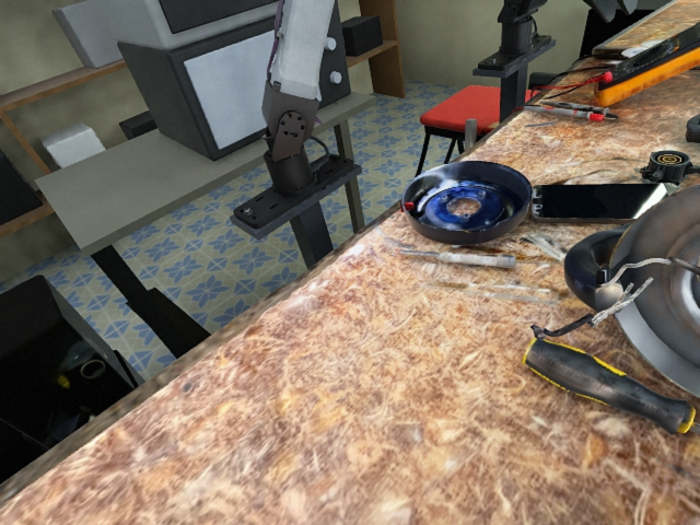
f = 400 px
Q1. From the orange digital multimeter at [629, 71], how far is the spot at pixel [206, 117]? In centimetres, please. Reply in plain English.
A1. That's roughly 94.1 centimetres.

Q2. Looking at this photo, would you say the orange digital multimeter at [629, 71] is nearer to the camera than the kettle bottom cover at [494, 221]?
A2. No.

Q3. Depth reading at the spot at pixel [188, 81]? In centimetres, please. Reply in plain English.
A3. Maybe 100.3 centimetres.

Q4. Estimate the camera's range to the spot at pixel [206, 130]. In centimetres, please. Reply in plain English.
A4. Roughly 108.4 centimetres.

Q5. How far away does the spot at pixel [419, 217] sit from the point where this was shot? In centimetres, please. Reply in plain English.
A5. Its depth is about 50.7 centimetres.

